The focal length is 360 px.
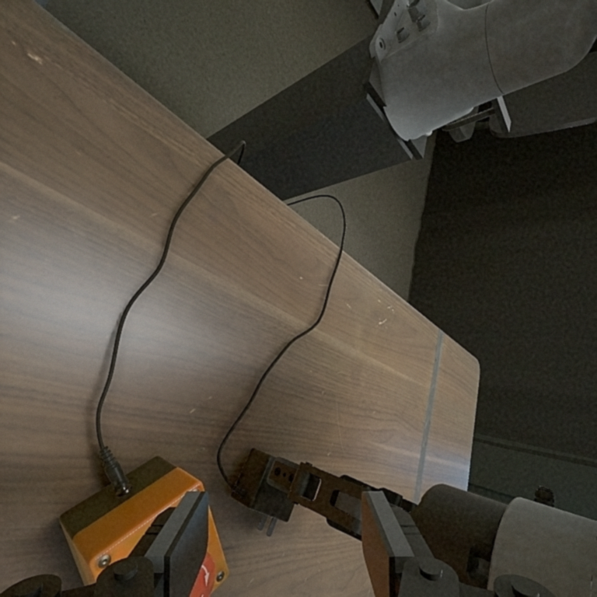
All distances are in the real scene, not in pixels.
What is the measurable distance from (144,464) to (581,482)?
1832 millimetres

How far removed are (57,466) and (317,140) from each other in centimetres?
56.6

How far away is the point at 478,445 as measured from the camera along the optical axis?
1.754 metres

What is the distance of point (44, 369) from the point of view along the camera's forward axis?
0.769 ft

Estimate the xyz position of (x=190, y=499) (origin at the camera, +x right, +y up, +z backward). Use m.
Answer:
(-0.035, -0.066, -0.120)

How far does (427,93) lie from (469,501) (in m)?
0.497

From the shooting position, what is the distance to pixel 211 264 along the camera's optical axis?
0.325 metres

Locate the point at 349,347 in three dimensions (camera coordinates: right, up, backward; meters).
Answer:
(0.065, -0.062, -0.465)

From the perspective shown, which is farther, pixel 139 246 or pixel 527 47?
pixel 527 47

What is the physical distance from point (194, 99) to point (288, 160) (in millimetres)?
832

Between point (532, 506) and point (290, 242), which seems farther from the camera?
point (290, 242)

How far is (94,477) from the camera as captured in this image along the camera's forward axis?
0.829 ft

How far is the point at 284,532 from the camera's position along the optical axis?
37.7 centimetres

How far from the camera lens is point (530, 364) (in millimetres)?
1745

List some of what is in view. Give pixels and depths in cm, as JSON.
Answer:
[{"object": "black block", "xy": [253, 497], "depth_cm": 31.4}]

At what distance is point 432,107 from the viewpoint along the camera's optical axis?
51.4 cm

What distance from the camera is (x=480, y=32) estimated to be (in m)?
0.441

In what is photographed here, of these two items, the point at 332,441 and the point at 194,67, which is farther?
the point at 194,67
